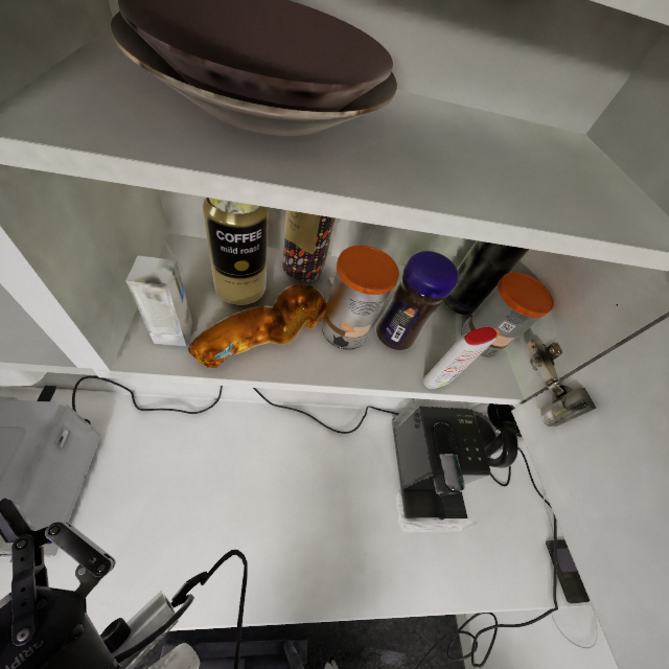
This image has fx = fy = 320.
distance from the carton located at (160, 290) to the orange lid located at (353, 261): 0.214 meters
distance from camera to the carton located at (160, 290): 0.336 meters
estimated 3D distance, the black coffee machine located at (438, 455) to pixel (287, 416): 0.496 meters
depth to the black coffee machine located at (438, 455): 0.868 meters
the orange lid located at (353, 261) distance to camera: 0.386 meters
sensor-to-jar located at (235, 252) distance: 0.395 meters
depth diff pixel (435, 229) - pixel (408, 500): -0.744 meters
